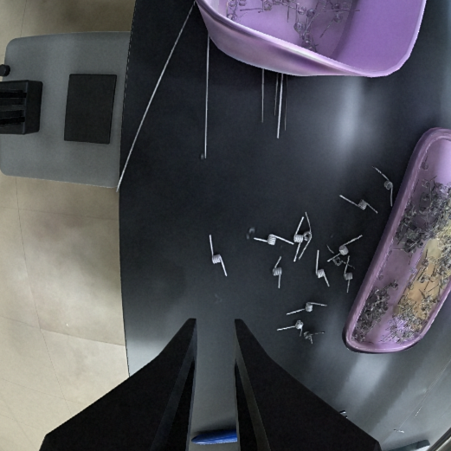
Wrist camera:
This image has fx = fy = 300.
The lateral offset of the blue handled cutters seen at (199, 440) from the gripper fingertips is 0.5 inches to the left.
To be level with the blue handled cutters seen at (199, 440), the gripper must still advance 1.2 inches.
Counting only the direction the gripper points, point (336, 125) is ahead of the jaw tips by 1.9 inches.
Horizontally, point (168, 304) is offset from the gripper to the left.
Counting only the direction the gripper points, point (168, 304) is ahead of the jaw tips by 1.7 inches.
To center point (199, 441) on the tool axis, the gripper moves 0.5 inches to the left and 6.4 inches down.
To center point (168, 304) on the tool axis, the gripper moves 1.0 inches to the left and 0.8 inches down.
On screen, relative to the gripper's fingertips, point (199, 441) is lower.
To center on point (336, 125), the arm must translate right.
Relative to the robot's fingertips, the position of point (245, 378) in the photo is lower.
